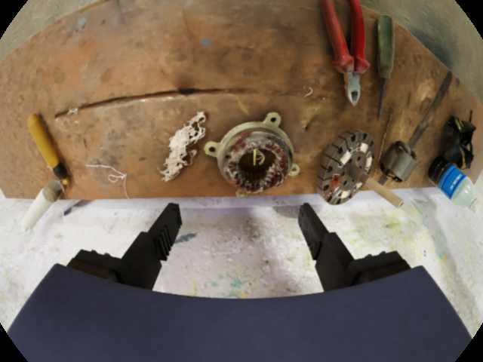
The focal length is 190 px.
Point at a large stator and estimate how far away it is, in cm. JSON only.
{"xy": [262, 181], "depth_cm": 26.7}
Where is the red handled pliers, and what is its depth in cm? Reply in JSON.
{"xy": [351, 71], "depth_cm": 19.1}
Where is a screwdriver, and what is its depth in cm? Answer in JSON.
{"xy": [388, 28], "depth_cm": 14.7}
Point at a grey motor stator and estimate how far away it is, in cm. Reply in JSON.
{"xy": [355, 174], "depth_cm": 25.7}
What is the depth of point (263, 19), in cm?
17.1
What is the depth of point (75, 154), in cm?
24.4
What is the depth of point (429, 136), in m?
0.280
